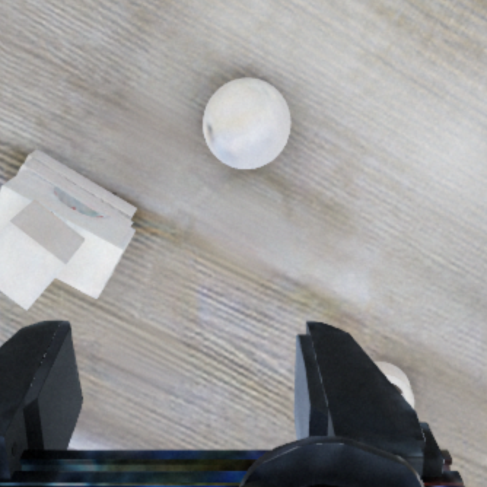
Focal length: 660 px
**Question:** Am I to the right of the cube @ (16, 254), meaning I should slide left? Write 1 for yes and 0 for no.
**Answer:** 1

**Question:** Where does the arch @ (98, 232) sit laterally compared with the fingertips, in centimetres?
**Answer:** Looks like 5 cm to the left.

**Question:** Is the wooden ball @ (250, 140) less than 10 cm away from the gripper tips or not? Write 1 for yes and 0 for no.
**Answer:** 0

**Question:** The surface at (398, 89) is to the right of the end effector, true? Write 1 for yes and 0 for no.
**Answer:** 1

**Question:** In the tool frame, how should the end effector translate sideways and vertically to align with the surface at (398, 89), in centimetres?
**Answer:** The gripper should go 9 cm to the right and 5 cm up.

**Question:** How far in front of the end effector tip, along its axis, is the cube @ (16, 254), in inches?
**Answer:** Close to 5 in.

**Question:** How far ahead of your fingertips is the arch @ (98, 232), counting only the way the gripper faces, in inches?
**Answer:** 6 in forward.

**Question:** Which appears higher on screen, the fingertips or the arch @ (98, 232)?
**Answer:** The arch @ (98, 232) is higher in the camera image.

